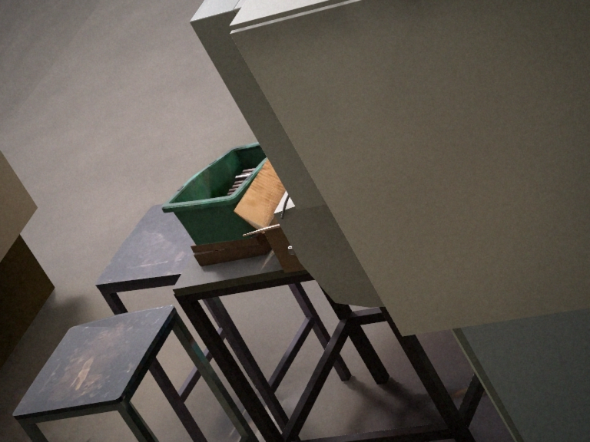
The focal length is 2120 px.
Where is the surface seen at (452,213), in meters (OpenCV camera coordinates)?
(0.278, -0.013, 3.764)

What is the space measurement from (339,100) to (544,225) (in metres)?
0.418

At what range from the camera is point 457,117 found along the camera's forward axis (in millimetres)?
3621

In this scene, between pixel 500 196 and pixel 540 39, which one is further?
pixel 500 196

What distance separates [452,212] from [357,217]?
0.618 ft

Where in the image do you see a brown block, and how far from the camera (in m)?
(223, 254), 4.522 m

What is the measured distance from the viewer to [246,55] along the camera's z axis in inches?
145.72

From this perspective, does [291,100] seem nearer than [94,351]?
Yes

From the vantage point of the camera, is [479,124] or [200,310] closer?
[479,124]

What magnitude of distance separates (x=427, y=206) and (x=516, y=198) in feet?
0.565

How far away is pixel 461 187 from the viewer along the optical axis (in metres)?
3.718

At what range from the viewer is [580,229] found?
3.681 metres

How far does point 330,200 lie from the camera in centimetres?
384.7

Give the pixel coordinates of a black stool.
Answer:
[113, 363]

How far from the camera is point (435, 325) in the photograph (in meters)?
3.954

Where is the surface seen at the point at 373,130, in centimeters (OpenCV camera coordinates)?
(13.7, -15.8, 370.6)

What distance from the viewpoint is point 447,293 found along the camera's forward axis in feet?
12.764

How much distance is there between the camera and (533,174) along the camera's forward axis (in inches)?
143.36

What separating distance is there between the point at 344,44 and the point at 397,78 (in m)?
0.108
